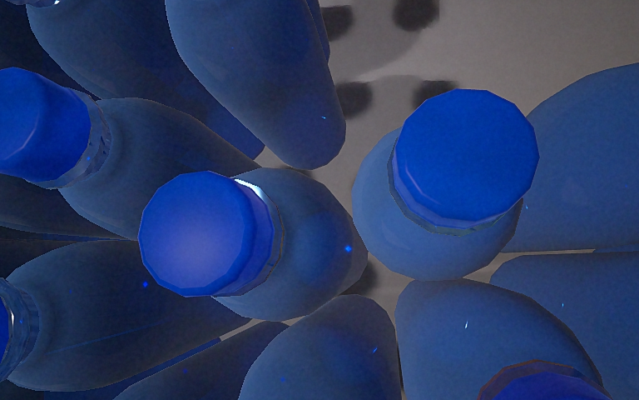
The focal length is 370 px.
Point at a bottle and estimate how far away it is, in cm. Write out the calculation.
Pixel: (292, 101)
Endpoints: (210, 93), (326, 57)
Apparent size = sqrt((326 - 210)^2 + (93 - 57)^2) = 121 px
True size ≈ 5.6 cm
Distance = focal length * true size / apparent size = 370 * 5.6 / 121 = 17.1 cm
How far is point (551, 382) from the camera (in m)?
0.072
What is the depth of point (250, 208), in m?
0.080
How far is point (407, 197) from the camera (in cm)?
8.2
